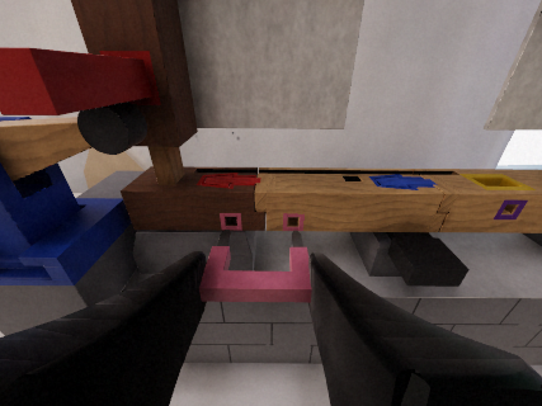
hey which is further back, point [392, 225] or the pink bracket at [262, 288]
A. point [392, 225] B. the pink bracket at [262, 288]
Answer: A
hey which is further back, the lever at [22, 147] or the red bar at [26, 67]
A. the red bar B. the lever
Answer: B
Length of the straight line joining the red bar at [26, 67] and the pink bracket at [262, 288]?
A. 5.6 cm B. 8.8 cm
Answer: B
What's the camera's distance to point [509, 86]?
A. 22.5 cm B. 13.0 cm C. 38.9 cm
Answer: B
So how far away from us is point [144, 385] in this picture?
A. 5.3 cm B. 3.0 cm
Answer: A
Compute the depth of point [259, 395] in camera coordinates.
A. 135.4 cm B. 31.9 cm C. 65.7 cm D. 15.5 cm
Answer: D
